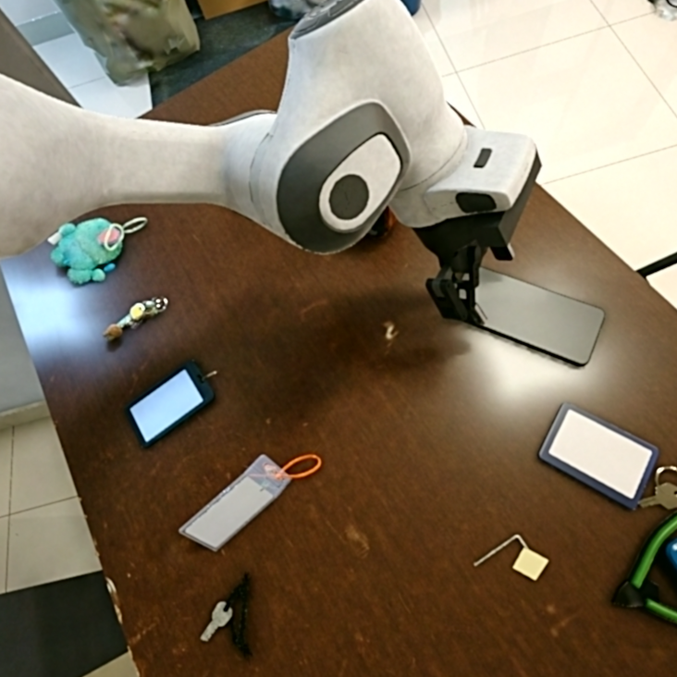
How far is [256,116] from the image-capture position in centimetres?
37.1

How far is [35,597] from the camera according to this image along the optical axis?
0.609 m

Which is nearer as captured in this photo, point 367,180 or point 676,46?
point 367,180

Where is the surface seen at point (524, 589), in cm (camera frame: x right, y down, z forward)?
(19.0, 25.6, 43.7)

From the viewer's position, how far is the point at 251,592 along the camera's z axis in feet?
1.554

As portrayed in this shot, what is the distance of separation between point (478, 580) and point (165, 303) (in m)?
0.526

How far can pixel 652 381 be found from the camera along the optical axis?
0.488 metres

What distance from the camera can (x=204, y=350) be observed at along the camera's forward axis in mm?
585

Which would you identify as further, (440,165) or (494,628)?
(494,628)

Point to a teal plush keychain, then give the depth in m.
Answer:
(105,243), 0.614 m

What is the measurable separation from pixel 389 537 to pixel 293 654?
0.152m

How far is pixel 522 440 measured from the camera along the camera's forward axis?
48.7cm

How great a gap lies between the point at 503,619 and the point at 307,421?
290mm

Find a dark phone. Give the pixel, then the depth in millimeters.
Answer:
(539, 313), 524 millimeters

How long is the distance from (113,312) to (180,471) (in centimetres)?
26.0

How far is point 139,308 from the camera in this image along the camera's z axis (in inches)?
23.66

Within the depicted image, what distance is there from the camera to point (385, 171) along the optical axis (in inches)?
12.02

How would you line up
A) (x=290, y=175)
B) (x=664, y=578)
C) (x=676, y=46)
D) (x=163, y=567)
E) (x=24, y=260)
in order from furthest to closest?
(x=676, y=46)
(x=24, y=260)
(x=163, y=567)
(x=664, y=578)
(x=290, y=175)

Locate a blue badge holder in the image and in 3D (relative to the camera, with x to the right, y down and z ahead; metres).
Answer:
(587, 457), at (0.272, 0.130, 0.466)

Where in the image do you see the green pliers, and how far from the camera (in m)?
(638, 588), 0.416 m

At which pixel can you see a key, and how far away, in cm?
(222, 610), 46.4 cm

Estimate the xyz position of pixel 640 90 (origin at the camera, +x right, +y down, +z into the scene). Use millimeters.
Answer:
(1075, -883, 1521)
